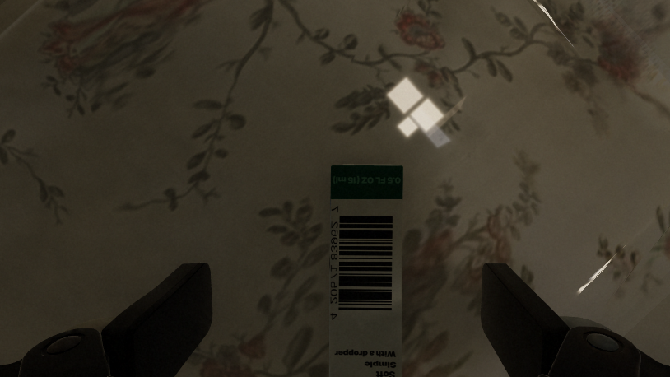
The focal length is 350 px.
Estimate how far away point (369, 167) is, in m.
0.10
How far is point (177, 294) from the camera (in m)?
0.09
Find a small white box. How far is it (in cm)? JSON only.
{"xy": [360, 216], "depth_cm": 10.4}
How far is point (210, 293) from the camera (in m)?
0.11
